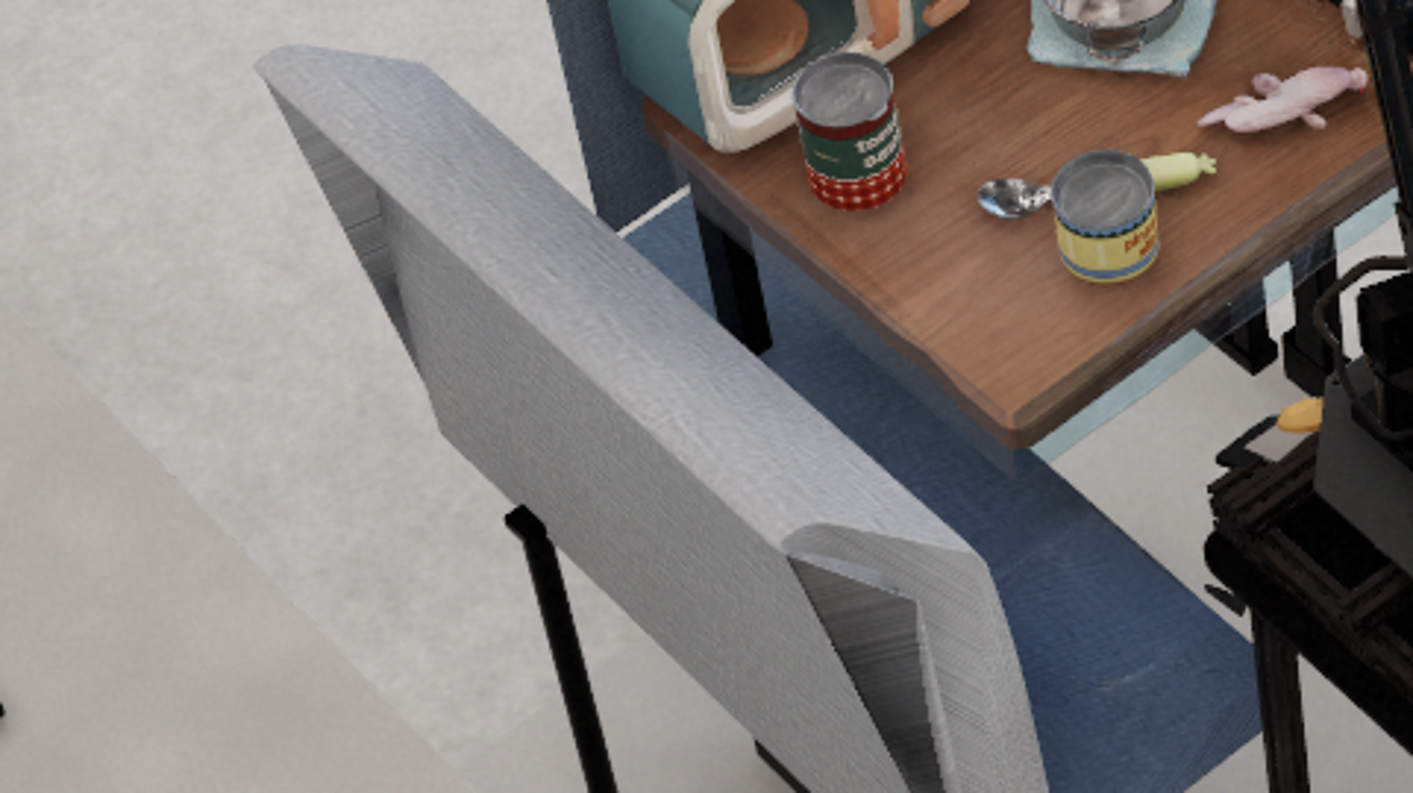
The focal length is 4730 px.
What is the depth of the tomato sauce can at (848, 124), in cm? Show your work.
Actual span: about 10.4 cm
Edges: (836, 53), (863, 211)
Span in the image = sqrt((863 - 836)^2 + (211 - 53)^2) = 160 px
Distance = focal length * actual span / span in the image = 4730 * 10.4 / 160 = 307.4 cm
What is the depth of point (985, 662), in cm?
282.6
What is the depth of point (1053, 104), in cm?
311.3
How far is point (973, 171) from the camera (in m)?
3.08
